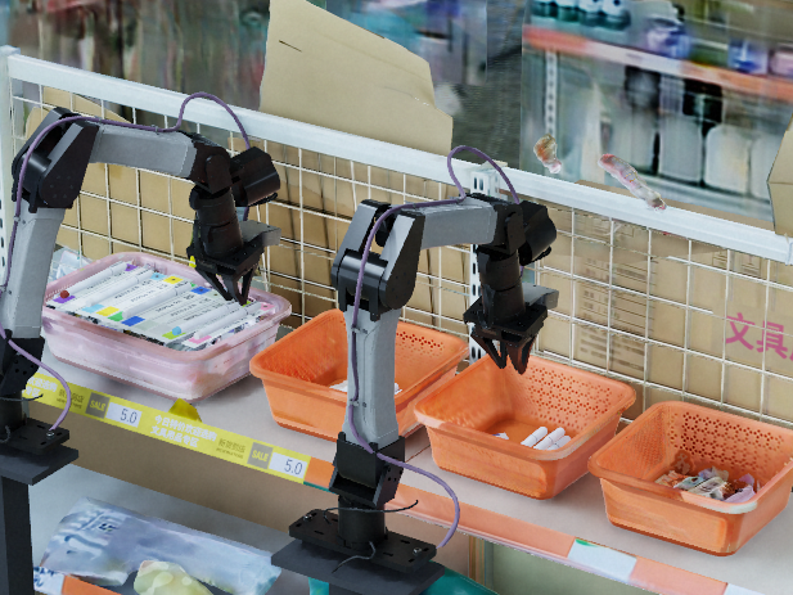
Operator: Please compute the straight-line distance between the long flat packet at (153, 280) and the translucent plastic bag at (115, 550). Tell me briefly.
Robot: Just about 0.42 m.
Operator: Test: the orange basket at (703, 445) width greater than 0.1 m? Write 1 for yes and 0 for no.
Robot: 1
